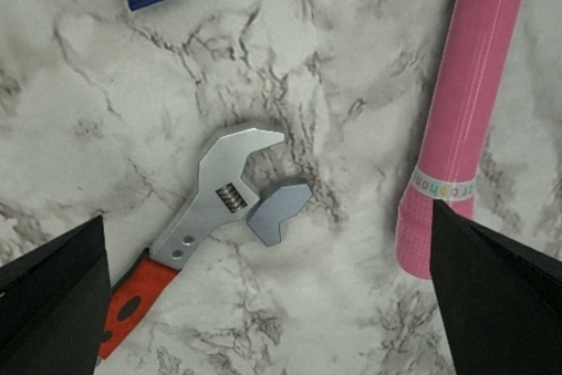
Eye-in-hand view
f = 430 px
Calculate the gripper-frame translation, excluding approach, that aligns the gripper with the pink microphone at (484,7). Reply in plain English. Needs 108 millimetres right and 78 millimetres up to point at the pink microphone at (484,7).
Relative to the TCP, is the red adjustable wrench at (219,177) off to the right? Return a boolean. False
Find the left/right offset of the spot at pixel (479,12) relative to the tips of the gripper. Tell me briefly. 106 millimetres right, approximately.
Say which of the spot at pixel (106,330) and the spot at pixel (187,245) is closer to the gripper's fingertips. Tell me briefly. closer: the spot at pixel (187,245)
How far must you still advance to be level with the red adjustable wrench? Tell me briefly. 174 millimetres.
